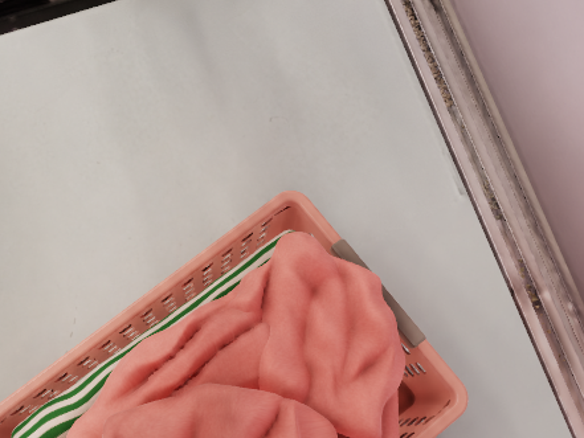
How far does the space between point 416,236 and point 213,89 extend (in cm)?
21.7

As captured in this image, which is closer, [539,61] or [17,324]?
[17,324]

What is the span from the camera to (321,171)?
2.116 feet

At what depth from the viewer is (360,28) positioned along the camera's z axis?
0.685 m

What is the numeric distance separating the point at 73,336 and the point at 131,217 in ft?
0.358

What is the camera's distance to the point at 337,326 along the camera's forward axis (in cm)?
48.3

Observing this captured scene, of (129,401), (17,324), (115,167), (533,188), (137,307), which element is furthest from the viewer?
(533,188)

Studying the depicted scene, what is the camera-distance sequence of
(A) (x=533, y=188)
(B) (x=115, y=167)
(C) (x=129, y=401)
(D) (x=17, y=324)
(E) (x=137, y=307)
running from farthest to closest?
(A) (x=533, y=188) > (B) (x=115, y=167) > (D) (x=17, y=324) > (E) (x=137, y=307) > (C) (x=129, y=401)

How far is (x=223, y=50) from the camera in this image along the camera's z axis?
66.8 centimetres

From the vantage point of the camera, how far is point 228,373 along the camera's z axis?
466mm

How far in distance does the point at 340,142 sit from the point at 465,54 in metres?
0.177

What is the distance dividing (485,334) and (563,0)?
10.37 inches

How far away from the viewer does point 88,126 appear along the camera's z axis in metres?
0.639

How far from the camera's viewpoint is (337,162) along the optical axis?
0.648 metres

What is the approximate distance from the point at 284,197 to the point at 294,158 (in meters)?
0.113

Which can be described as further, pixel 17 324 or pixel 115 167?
pixel 115 167

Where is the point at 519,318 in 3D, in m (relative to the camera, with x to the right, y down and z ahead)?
(0.185, 0.081, 0.625)

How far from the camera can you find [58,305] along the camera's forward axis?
596 millimetres

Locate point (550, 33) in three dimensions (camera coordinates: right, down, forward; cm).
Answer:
(20.1, -14.5, 60.6)

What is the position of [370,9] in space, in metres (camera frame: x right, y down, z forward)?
(0.070, -0.190, 0.690)

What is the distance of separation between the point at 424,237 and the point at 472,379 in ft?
0.397

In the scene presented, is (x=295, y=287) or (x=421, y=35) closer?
(x=295, y=287)

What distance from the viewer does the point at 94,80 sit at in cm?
65.1
